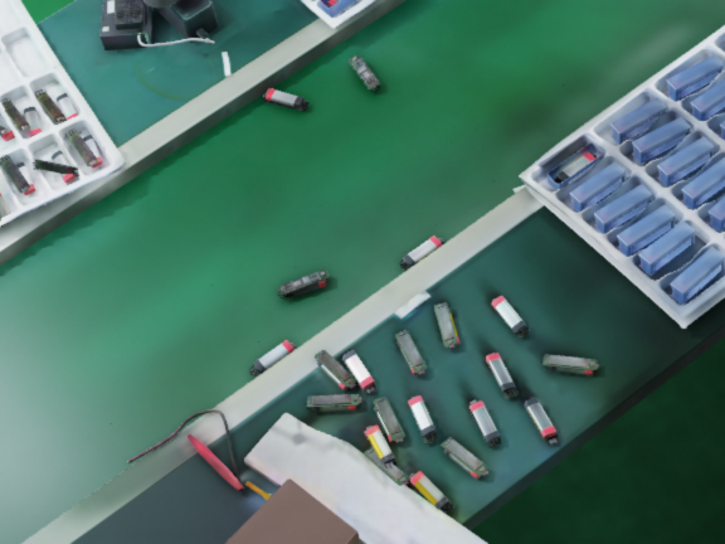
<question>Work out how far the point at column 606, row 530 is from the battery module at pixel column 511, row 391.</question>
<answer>around 0.78 metres</answer>
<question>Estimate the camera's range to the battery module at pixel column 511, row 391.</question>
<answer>around 2.19 metres</answer>
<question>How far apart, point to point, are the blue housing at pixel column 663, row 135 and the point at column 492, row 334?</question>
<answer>around 0.36 metres</answer>
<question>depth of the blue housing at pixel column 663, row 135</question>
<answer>around 2.34 metres</answer>
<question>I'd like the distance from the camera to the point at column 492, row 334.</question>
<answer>around 2.25 metres</answer>
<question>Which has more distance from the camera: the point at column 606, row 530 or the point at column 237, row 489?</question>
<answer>the point at column 606, row 530</answer>
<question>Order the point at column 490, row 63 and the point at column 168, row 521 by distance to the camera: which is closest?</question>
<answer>the point at column 168, row 521</answer>
